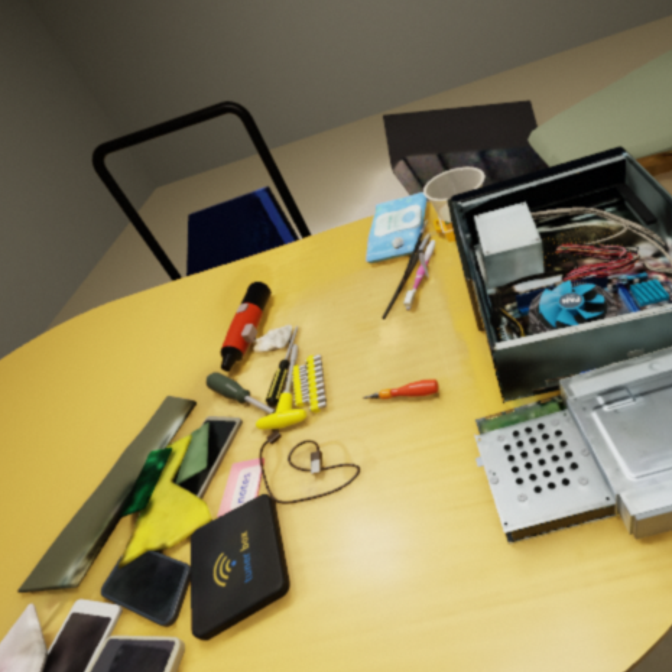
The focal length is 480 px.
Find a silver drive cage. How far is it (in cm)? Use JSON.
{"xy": [612, 441], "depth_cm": 46.5}
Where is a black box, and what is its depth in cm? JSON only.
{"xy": [253, 545], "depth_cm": 53.8}
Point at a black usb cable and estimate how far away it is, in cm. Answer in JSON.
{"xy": [314, 457], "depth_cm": 60.7}
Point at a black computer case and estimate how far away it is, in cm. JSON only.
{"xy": [486, 227], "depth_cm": 75.1}
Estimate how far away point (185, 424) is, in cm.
74.7
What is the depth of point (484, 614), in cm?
43.5
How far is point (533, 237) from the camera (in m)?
0.696
